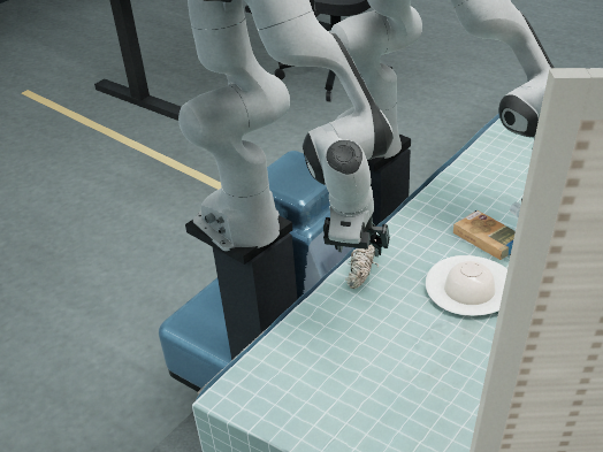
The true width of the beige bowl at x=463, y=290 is 11 centimeters.
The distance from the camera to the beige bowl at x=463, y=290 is 176 centimeters.
